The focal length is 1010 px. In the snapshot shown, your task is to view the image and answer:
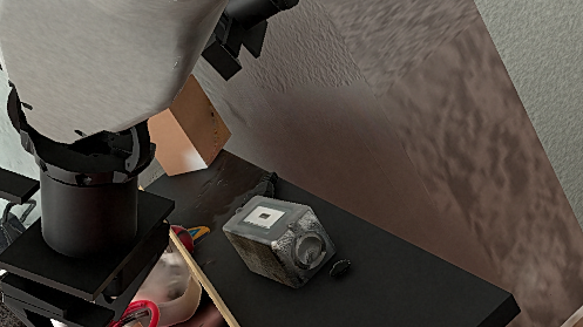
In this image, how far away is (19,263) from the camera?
61.0 cm

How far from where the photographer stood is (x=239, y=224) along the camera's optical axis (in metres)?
0.952

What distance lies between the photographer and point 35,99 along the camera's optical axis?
521mm

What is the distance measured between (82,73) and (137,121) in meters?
0.042

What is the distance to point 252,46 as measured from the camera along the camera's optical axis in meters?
1.121

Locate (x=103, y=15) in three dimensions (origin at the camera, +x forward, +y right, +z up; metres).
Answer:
(0.415, -0.075, 0.060)

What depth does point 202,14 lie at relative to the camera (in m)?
0.409

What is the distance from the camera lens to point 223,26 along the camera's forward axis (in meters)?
1.107

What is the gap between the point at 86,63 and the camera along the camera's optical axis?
457 millimetres

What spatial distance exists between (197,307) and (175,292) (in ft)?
0.140

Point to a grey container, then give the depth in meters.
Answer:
(282, 253), 0.898 meters

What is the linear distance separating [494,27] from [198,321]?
81.7cm

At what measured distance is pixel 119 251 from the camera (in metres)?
0.627

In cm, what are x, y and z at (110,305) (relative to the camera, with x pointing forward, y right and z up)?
(71.3, -12.5, -9.8)
